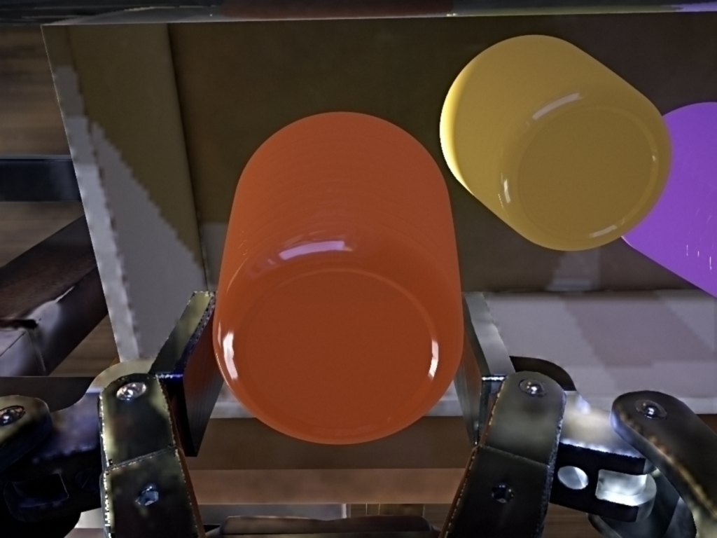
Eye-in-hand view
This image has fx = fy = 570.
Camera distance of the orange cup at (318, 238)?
4.6 inches.
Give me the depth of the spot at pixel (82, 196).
7.3 inches.
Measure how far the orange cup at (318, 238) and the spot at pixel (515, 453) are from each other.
2.2 inches.
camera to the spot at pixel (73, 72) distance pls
6.7 inches.
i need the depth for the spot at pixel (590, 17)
9.5 inches.
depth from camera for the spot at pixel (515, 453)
3.5 inches.
